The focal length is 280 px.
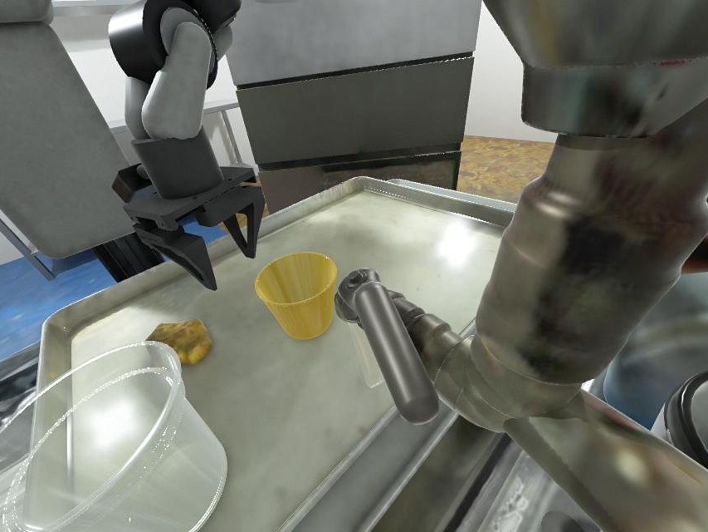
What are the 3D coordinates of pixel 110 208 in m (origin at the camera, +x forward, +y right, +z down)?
(0.415, -0.391, -0.092)

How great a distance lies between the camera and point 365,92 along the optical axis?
4.490 ft

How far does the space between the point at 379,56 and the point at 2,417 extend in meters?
1.601

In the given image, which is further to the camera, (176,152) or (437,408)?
(176,152)

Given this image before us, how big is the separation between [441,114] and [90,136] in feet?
4.781

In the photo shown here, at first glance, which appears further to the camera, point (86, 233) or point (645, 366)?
point (86, 233)

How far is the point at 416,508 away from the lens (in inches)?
13.21

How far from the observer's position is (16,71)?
12.00 inches

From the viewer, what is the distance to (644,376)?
0.698 ft

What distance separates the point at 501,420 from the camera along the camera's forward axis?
0.301 ft

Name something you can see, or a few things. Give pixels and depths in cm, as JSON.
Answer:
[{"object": "yellow cup", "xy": [309, 291], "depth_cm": 35.1}, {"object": "metal tap", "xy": [541, 303], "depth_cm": 6.4}, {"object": "tap lever", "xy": [368, 298], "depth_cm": 9.4}]

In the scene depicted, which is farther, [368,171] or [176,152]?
[368,171]

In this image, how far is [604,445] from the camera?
7.5 centimetres

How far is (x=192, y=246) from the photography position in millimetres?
220

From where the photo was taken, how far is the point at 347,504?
21.9 centimetres

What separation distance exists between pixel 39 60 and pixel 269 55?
1.209 m

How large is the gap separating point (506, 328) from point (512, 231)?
0.081 feet

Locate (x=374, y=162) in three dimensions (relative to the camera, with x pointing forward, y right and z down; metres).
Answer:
(1.562, 0.106, -0.580)
